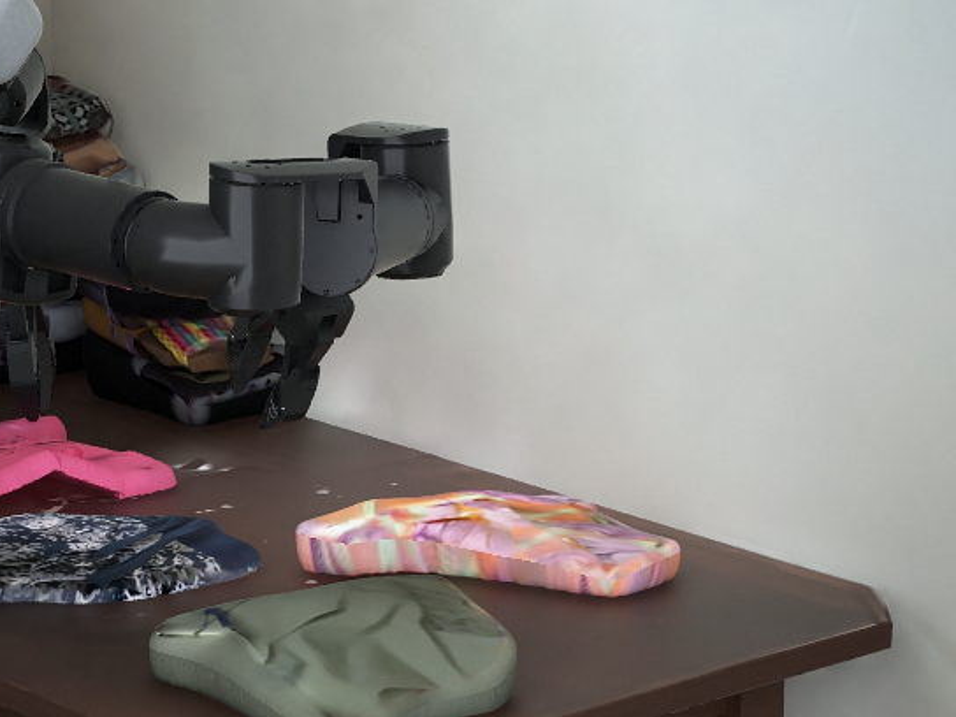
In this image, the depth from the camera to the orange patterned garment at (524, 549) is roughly twelve feet.
